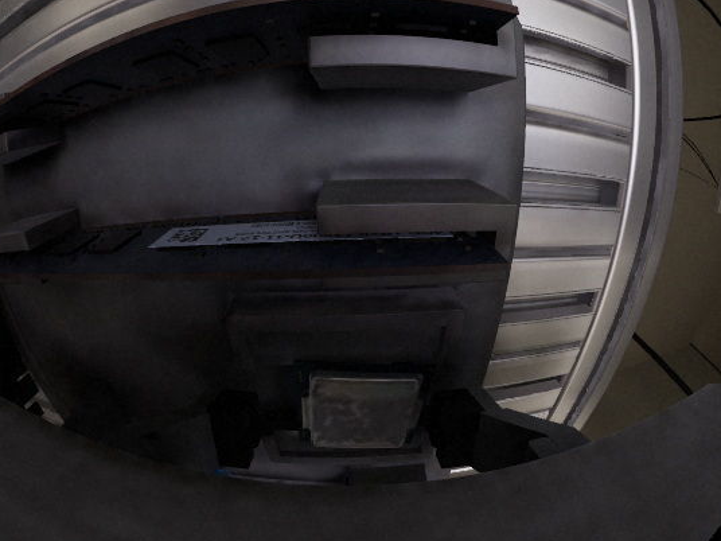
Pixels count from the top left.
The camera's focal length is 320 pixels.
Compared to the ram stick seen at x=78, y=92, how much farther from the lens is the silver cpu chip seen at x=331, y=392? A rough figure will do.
0.04 m.
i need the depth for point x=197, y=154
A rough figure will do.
0.06 m.
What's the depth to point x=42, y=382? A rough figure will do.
0.10 m.
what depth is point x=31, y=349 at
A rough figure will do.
0.09 m.
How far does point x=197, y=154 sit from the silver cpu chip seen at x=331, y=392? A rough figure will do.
0.07 m.
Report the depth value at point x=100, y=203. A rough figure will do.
0.07 m.
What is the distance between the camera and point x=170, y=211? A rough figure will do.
0.07 m.
